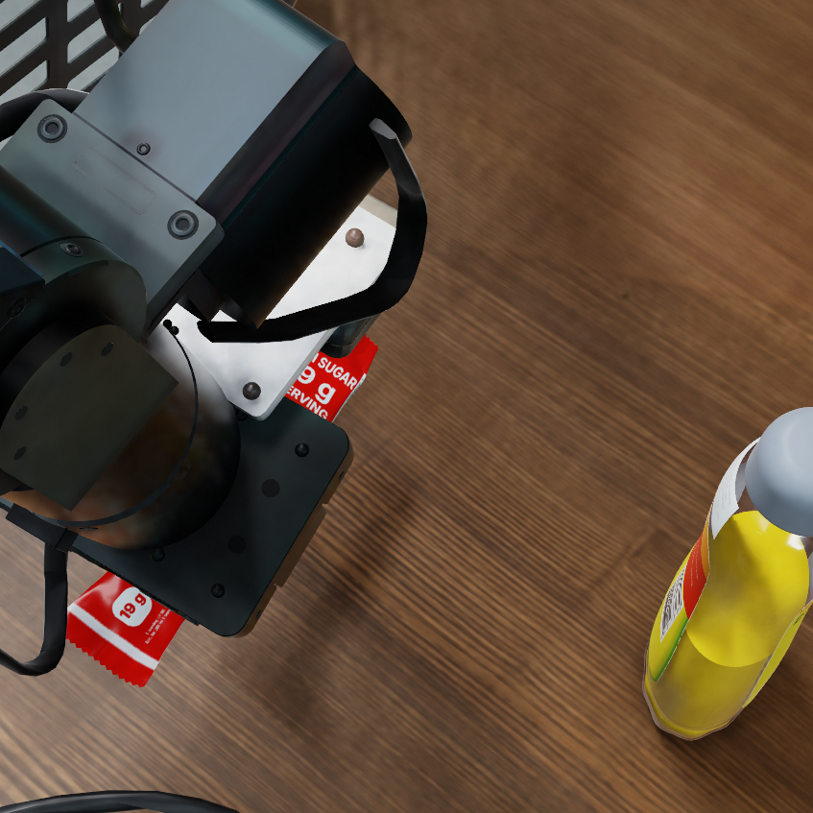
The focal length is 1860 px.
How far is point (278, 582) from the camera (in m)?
0.515
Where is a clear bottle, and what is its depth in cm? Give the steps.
Pixel: (717, 611)
Endpoints: (681, 565), (795, 634)
Apparent span = √((795 − 681)² + (634 − 565)²) = 133 px
True span ≈ 4.3 cm
Distance = focal length × true span / apparent span = 1860 × 4.3 / 133 = 60.1 cm
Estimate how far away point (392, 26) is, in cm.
81.6
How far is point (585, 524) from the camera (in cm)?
70.0
